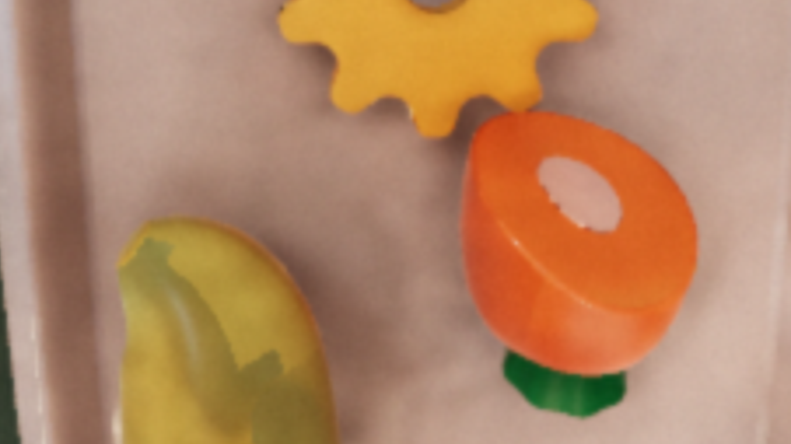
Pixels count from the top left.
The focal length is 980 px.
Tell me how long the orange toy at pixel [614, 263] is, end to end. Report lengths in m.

0.049 m

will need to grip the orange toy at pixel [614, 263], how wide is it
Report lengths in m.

0.033 m

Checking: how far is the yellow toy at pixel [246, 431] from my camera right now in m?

0.137 m

